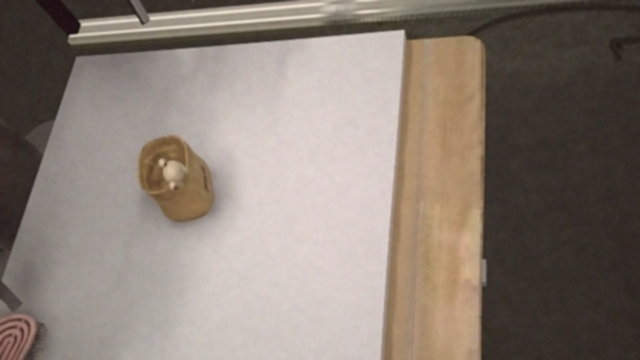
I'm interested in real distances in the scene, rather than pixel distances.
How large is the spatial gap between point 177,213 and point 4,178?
0.30 m

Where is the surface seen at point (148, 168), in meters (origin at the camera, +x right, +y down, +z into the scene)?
(-0.205, -0.014, 0.790)

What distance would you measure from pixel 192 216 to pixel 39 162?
1.115 ft

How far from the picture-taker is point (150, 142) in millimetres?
779

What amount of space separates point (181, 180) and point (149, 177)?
6.6cm

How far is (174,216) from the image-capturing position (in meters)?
0.79

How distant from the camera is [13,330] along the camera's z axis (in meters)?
0.77

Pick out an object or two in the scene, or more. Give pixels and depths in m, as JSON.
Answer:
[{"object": "brown bag-shaped holder", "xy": [166, 172], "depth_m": 0.724}, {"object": "pink hairbrush", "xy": [17, 348], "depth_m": 0.749}]

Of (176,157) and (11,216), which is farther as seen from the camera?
(11,216)

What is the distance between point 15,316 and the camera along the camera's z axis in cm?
77.6

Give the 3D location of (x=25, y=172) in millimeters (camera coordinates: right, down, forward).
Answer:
(-424, -11, 952)

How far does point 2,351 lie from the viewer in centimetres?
75.3

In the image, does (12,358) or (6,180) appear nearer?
(12,358)

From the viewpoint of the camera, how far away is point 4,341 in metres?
0.76

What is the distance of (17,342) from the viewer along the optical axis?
75.1 cm

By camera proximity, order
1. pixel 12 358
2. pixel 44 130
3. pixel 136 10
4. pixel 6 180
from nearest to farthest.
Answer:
pixel 12 358 < pixel 136 10 < pixel 6 180 < pixel 44 130

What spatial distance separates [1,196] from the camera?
36.40 inches

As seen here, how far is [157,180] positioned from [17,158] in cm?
26.7
